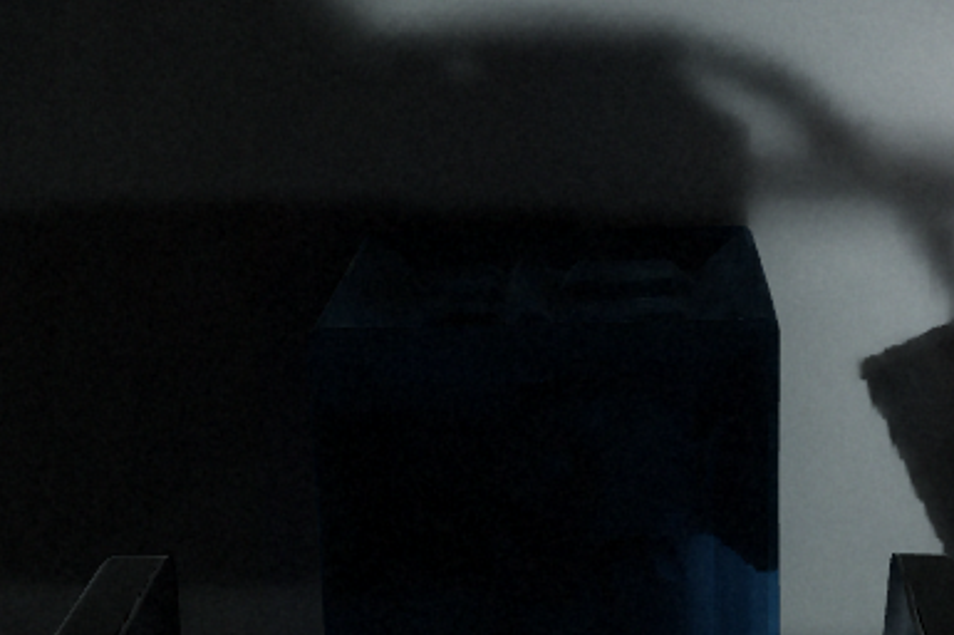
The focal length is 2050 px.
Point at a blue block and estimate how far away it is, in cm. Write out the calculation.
Pixel: (514, 512)
Edge pixels: (315, 497), (777, 489)
Size in pixels = sqrt((777 - 315)**2 + (497 - 489)**2) = 462 px
Real size ~ 5.3 cm
Distance = focal length * real size / size in pixels = 2050 * 5.3 / 462 = 23.5 cm
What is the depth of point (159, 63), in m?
0.28
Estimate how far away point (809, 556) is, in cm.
29.4
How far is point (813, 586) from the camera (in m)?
0.29
